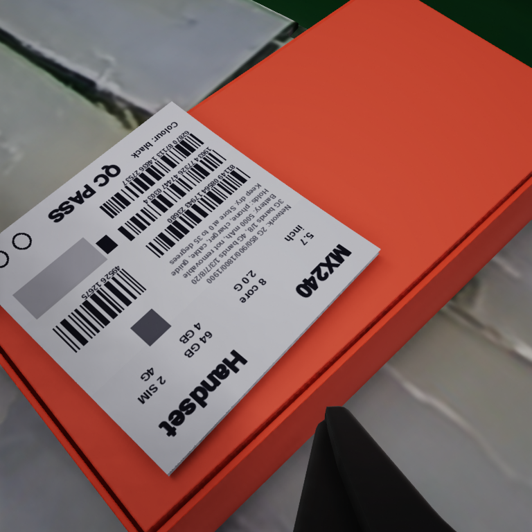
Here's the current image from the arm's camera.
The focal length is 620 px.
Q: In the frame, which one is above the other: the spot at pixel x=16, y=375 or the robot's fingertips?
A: the spot at pixel x=16, y=375
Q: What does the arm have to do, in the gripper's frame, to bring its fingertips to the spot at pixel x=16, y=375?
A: 7.1 centimetres left, then 2.5 centimetres down, then 5.0 centimetres forward
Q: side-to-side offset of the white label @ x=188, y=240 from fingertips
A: 3.1 centimetres left
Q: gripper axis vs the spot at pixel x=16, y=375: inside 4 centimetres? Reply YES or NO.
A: NO
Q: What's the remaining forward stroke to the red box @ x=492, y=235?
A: approx. 9.8 centimetres
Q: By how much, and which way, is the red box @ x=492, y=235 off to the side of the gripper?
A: 5.9 centimetres right
